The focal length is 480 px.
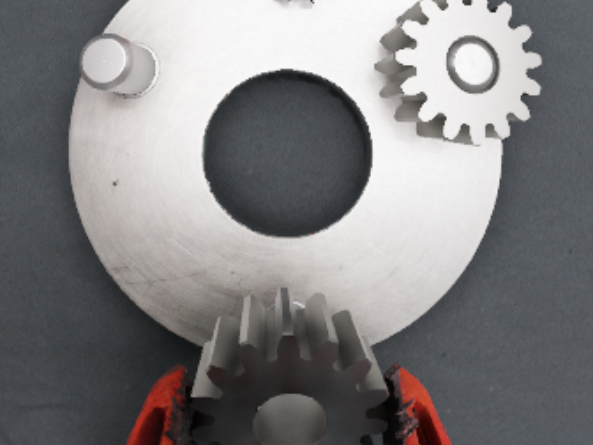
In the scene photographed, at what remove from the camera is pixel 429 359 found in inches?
6.63

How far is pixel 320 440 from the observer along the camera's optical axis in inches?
3.71

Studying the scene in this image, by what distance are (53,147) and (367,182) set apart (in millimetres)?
103

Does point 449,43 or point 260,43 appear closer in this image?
point 449,43

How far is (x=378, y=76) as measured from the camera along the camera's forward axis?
0.458 ft

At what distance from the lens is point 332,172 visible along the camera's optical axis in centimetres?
15.3

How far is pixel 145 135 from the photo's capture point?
14.0 cm

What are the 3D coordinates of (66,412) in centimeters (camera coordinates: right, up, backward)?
(-9.2, -7.4, -16.7)

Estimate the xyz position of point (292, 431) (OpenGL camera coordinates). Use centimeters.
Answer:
(-0.1, -4.7, -10.2)

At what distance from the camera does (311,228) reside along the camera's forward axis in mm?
155

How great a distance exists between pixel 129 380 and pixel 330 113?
11.8 cm

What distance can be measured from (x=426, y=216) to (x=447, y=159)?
0.062 ft

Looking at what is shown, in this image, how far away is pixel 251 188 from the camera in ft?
0.501

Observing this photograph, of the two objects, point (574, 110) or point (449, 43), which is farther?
point (574, 110)

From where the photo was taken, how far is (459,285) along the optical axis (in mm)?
163

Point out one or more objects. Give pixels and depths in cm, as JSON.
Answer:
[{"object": "gear", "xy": [295, 391], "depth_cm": 9.1}]

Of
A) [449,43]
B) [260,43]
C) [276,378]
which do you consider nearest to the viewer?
[276,378]

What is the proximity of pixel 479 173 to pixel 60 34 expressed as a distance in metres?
0.143
